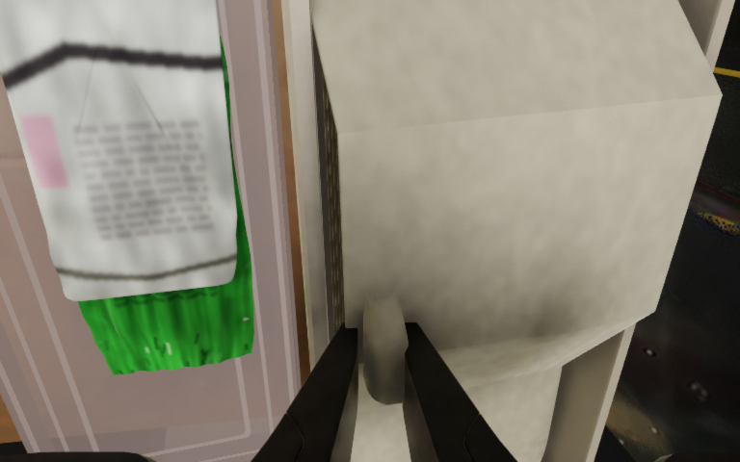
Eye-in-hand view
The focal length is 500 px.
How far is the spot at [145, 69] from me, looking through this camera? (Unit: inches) around 5.9 inches
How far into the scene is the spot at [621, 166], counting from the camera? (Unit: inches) around 4.7 inches
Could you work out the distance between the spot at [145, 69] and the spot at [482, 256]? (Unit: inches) around 4.4 inches
